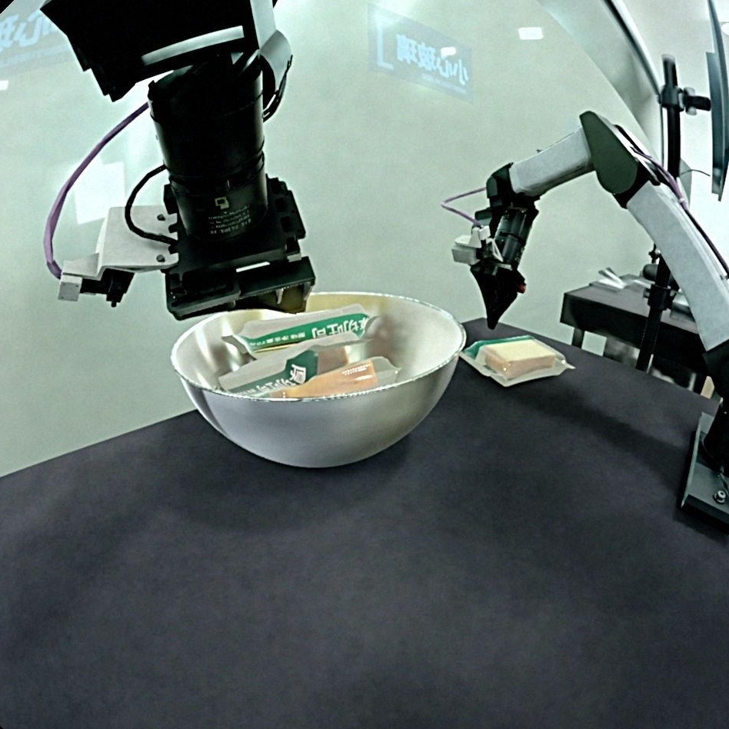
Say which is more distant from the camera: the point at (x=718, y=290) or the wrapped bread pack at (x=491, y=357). the wrapped bread pack at (x=491, y=357)
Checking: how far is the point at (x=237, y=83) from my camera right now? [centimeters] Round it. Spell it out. twelve centimetres
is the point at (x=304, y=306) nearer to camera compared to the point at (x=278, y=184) no
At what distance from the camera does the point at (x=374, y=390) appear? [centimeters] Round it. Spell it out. twenty-two centimetres
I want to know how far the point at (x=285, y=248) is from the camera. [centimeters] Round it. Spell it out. twenty-one centimetres
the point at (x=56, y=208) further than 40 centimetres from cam no
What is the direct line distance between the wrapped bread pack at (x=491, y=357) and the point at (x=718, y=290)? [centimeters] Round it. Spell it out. thirty-three centimetres
